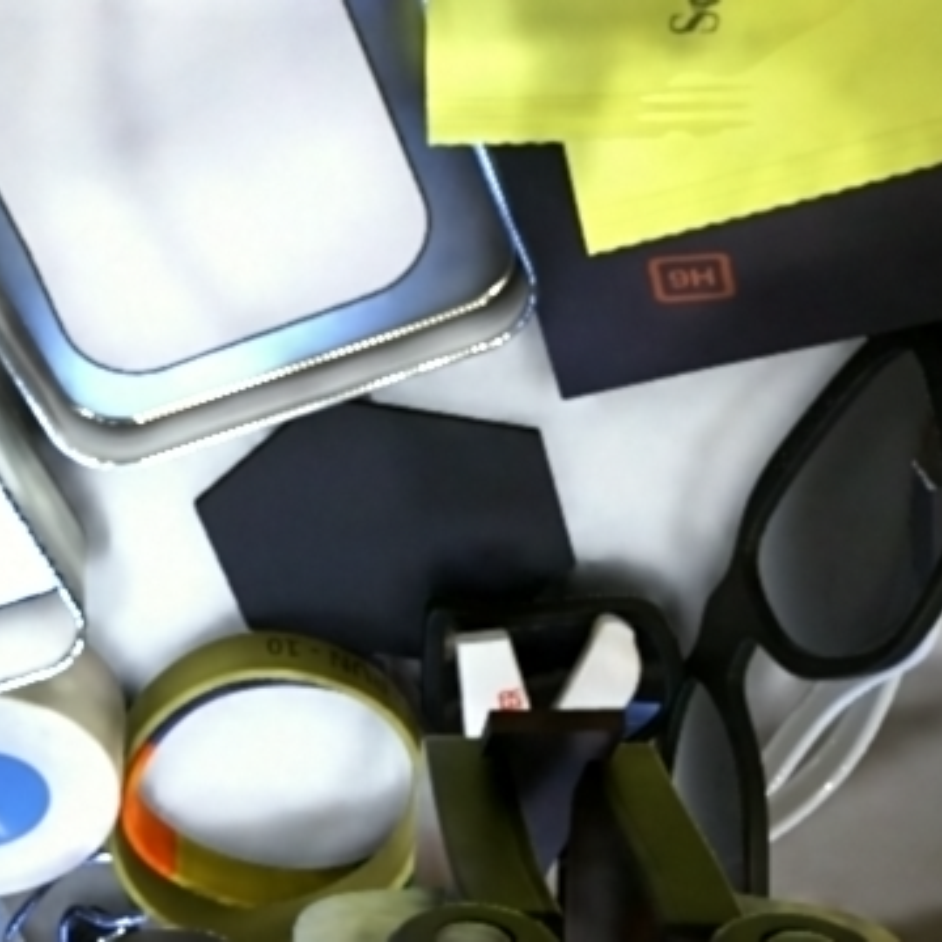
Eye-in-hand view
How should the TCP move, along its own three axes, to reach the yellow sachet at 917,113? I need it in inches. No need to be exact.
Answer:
right 3 in, up 2 in, forward 4 in
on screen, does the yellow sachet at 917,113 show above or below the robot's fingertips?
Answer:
above
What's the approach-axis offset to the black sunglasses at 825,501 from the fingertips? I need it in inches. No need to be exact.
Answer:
about 6 in
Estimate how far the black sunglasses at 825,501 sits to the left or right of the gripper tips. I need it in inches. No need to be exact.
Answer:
right 3 in
